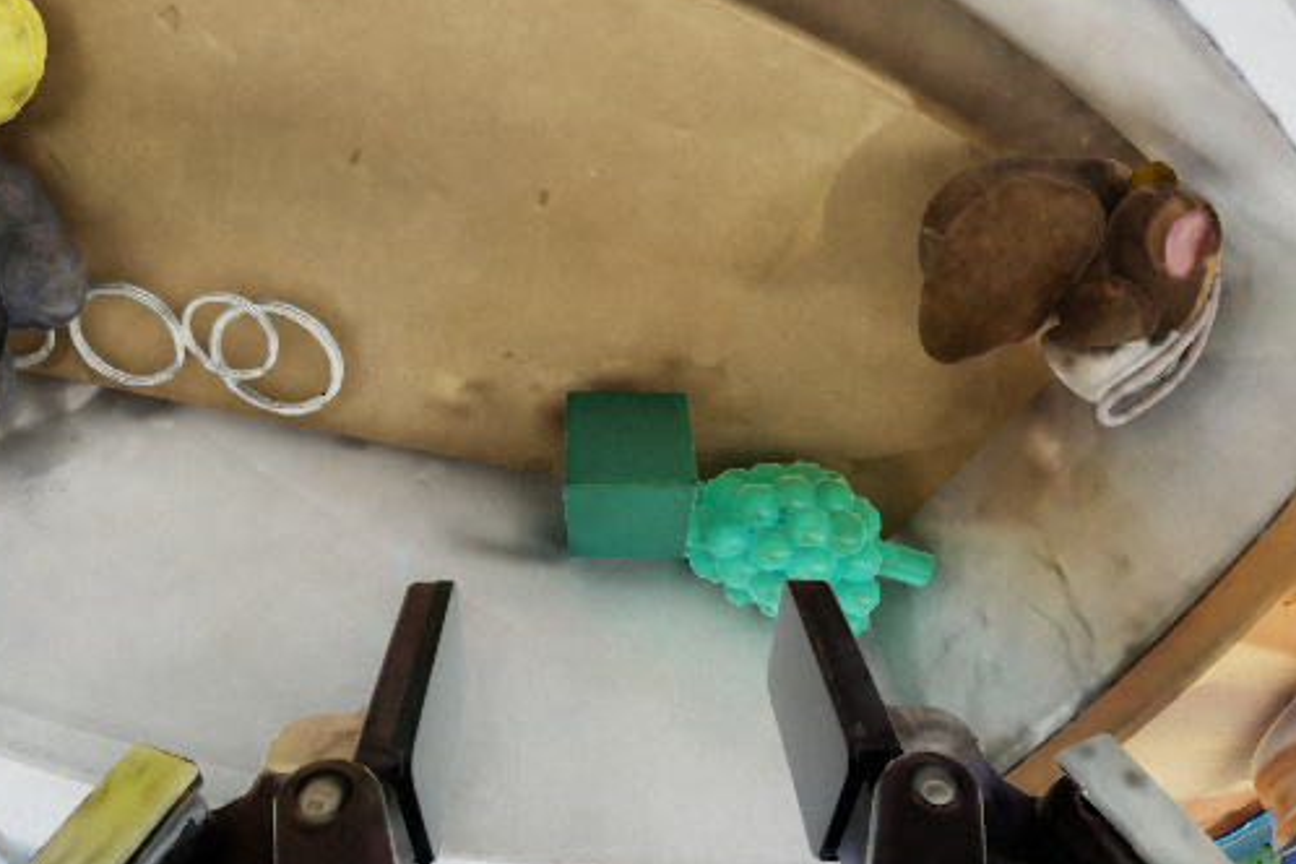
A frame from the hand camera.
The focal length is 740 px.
how wide the green block is? (in millimetres) Format: JSON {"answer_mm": 29}
distance from camera to the brown toy at column 1107, row 266? (in millimetres) Format: JSON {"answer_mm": 100}
If I'm looking through this camera, how far away is the wire ring at column 92, row 292? (in millimetres) Format: JSON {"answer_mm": 137}
